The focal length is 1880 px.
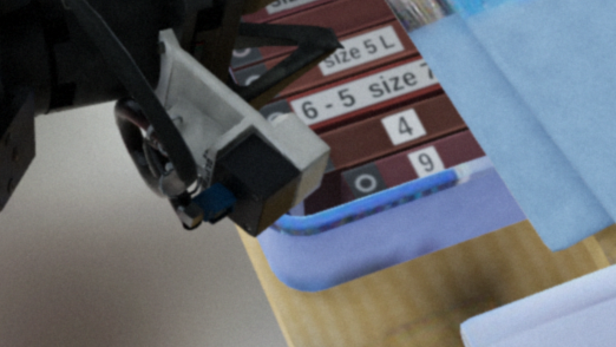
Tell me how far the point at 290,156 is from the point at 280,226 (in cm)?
27.1

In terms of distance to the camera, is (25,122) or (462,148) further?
(462,148)

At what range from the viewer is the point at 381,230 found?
3.731ft

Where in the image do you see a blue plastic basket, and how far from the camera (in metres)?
[402, 216], 1.132 metres

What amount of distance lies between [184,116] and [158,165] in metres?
0.03

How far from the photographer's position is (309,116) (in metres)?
1.17

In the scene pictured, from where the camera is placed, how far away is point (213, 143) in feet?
2.65

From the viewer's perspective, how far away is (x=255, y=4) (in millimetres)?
832

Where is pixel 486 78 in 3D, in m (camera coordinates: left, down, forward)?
(-0.086, -0.046, 0.899)

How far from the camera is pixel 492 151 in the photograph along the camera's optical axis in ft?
2.87

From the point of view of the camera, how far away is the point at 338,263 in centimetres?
115.3

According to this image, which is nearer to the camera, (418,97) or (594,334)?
(594,334)

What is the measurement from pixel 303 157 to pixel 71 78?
108 mm

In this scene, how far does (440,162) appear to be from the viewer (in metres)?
1.15

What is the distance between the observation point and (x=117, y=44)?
2.493 feet

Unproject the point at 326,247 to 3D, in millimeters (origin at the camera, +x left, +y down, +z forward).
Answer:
(-11, 44, 1127)

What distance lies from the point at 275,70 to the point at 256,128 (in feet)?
0.31

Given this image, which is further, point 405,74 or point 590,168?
point 405,74
